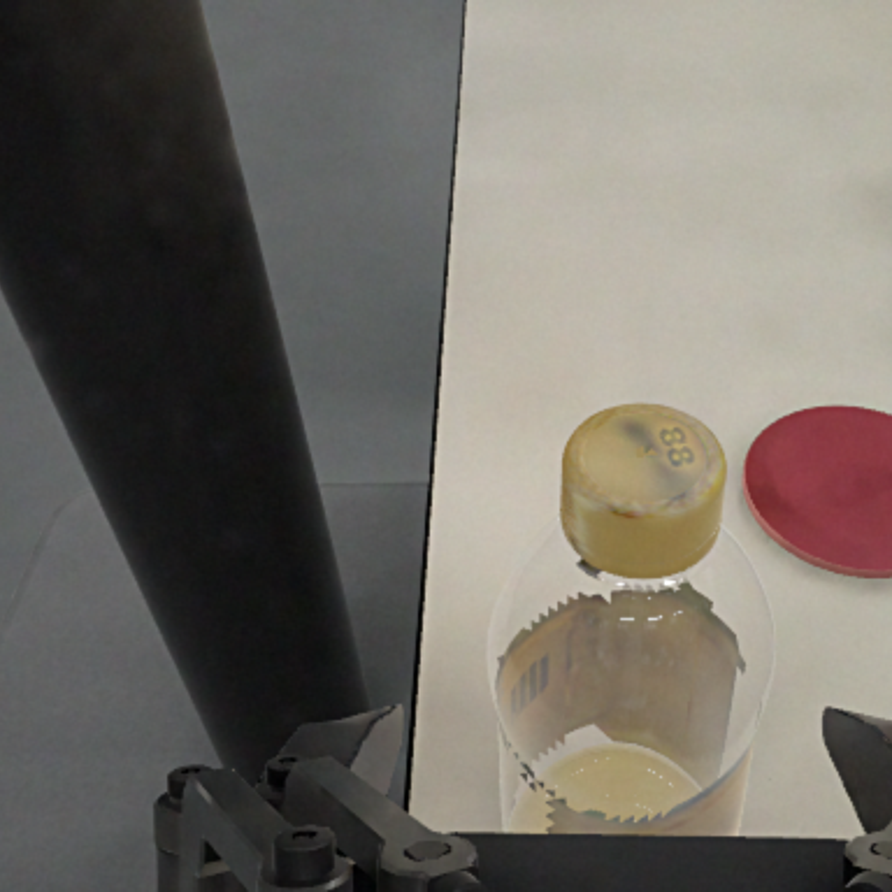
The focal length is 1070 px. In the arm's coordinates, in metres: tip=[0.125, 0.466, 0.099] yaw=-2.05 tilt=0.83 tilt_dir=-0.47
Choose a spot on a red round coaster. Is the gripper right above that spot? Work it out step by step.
Red round coaster: at (802, 475)
Spot straight below the gripper: (603, 873)
Error right in the picture ≈ 0.083 m
Error up in the picture ≈ 0.168 m
Picture right, in the arm's axes = (cos(yaw), sin(yaw)) = (cos(-2.05), sin(-2.05)) = (-0.461, -0.887)
Picture up, in the arm's axes = (-sin(yaw), cos(yaw)) = (0.887, -0.461)
Move = error right · picture right + error up · picture up = 0.083 · (-0.461, -0.887) + 0.168 · (0.887, -0.461) = (0.111, -0.151) m
Goal = tip + move = (0.125, 0.466) + (0.111, -0.151) = (0.236, 0.315) m
Length of the move = √(0.111² + (-0.151)²) = 0.187 m
Lined up (within 0.02 m)? 0.187 ≥ 0.02, so no
